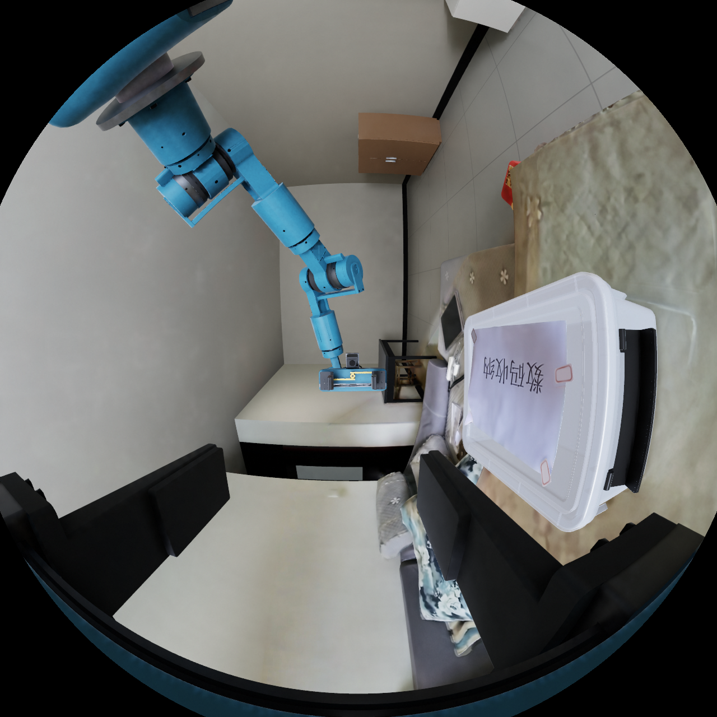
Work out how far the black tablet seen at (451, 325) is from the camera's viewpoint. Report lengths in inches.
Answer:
68.1 inches.
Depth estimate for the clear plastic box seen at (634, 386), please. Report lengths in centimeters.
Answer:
13.2 centimeters.
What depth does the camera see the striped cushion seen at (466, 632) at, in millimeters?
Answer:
725 millimeters.
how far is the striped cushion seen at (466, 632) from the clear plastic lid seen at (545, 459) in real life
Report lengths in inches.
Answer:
53.8 inches.
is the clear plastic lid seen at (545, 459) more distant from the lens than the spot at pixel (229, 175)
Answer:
No.
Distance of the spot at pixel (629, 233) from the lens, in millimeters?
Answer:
173 millimeters.
